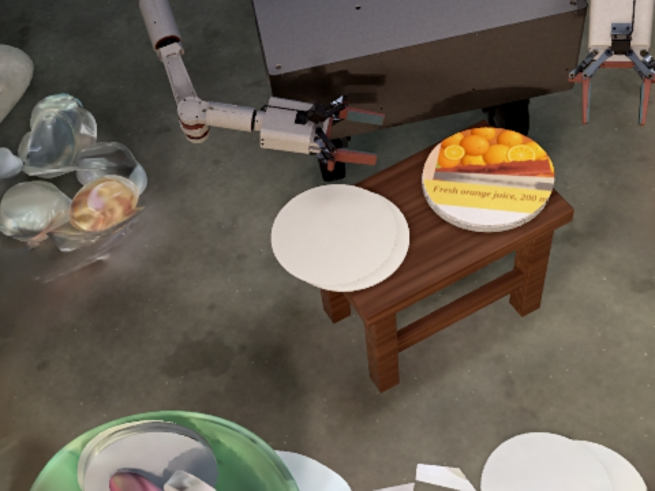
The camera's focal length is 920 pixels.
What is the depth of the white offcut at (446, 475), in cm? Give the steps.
Actual span ≈ 8.8 cm
Endpoints: (416, 469), (469, 481)
Span in the image = √((469 - 416)² + (481 - 469)²) = 54 px
Depth = focal length × actual span / span in the image = 920 × 8.8 / 54 = 149.9 cm
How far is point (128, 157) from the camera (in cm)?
202.5
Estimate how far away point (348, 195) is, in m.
1.541
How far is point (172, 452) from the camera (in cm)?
137.4
